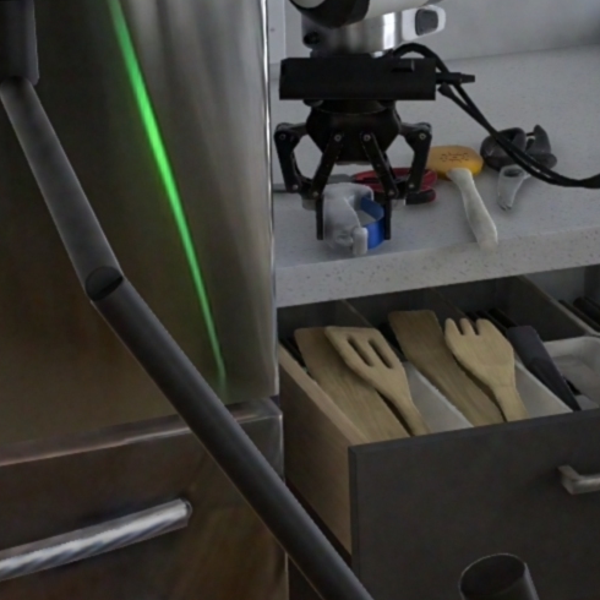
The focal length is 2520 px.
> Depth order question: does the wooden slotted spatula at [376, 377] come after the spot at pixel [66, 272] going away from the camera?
Yes.
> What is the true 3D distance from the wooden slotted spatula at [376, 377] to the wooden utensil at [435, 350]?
Around 0.08 m.
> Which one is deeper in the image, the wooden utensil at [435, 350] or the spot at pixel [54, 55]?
The wooden utensil at [435, 350].
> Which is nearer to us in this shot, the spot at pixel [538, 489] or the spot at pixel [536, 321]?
The spot at pixel [538, 489].
